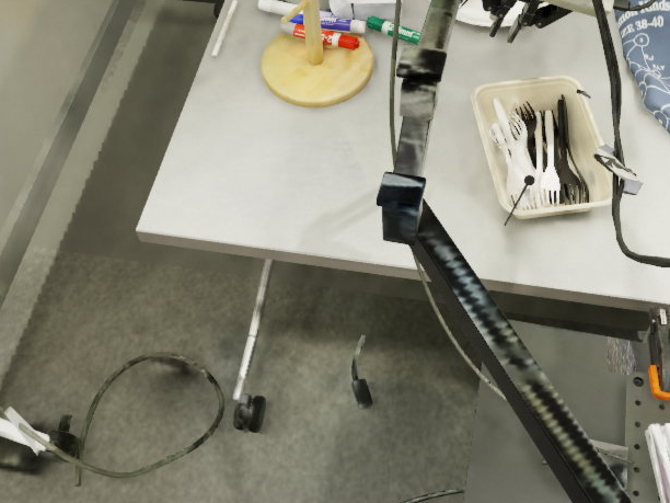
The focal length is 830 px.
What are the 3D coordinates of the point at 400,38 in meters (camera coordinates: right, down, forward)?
(0.099, -0.321, 1.249)

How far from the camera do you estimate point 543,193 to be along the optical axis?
3.486ft

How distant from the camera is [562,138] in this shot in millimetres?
1117

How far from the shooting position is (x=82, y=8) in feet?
6.621

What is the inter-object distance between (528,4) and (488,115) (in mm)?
155

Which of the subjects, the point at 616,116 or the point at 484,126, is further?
the point at 484,126

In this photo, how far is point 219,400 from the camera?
5.688ft

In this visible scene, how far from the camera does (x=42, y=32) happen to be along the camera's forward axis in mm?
1848

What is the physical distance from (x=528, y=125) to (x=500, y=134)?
0.136ft

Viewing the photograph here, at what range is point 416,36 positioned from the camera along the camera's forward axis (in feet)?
4.046

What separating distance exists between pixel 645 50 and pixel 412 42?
0.341m

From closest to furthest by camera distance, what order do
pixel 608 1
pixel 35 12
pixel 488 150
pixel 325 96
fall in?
1. pixel 608 1
2. pixel 488 150
3. pixel 325 96
4. pixel 35 12

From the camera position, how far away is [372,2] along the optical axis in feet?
4.127

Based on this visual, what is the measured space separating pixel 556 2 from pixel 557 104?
20.4 cm

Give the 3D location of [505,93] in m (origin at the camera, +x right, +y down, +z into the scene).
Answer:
(0.235, -0.217, 1.135)

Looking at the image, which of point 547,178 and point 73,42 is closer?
point 547,178

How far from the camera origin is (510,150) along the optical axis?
1103 millimetres
